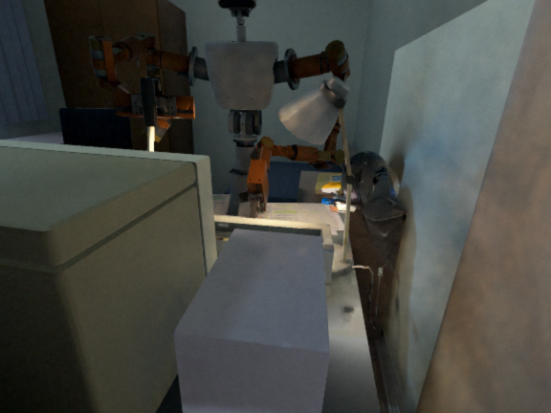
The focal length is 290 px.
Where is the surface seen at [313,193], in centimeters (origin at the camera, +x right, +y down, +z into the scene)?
(19.1, -6.4, 145.7)

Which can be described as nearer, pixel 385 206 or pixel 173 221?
pixel 173 221

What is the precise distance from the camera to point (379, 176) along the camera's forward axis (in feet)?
4.144

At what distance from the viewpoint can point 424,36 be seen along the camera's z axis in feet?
3.967

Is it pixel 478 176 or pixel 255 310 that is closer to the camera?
pixel 255 310

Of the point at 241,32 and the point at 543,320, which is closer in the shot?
the point at 543,320

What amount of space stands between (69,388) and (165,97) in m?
0.517

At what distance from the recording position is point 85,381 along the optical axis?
9.25 inches

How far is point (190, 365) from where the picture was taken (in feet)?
0.908

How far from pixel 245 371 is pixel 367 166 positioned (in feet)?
3.626

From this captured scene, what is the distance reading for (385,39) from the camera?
187.1 cm

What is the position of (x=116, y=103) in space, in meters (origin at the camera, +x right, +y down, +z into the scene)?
(-0.324, -0.209, 0.586)

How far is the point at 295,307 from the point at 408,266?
42.14 inches

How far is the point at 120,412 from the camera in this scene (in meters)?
0.278

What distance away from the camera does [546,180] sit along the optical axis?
0.447 metres

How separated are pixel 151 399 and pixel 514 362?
22.37 inches

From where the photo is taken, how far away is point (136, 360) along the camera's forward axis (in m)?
0.296
